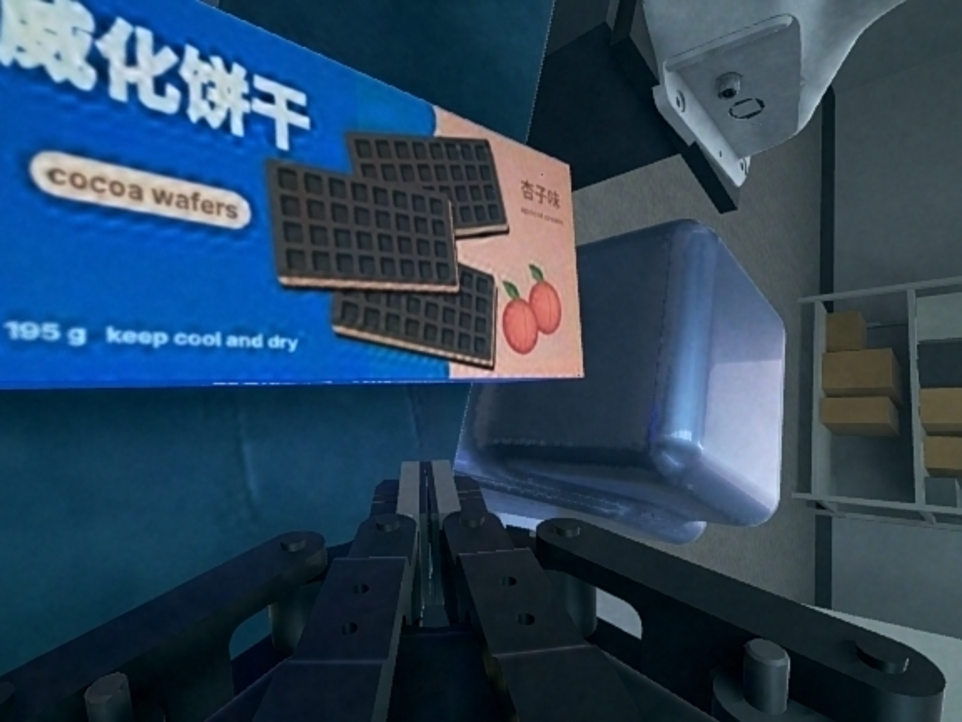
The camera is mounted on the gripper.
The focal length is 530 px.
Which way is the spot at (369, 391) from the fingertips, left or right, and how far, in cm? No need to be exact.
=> 2cm to the left, approximately.
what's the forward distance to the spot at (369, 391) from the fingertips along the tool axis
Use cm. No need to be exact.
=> Approx. 7cm.
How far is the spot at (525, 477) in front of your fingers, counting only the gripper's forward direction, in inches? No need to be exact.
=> Approx. 11in.
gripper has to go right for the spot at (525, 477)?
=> yes
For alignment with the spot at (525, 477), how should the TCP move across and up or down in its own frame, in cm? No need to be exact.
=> It's 9cm to the right and 11cm down in the gripper's frame.
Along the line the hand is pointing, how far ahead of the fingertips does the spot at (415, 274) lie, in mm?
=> Something like 36mm.
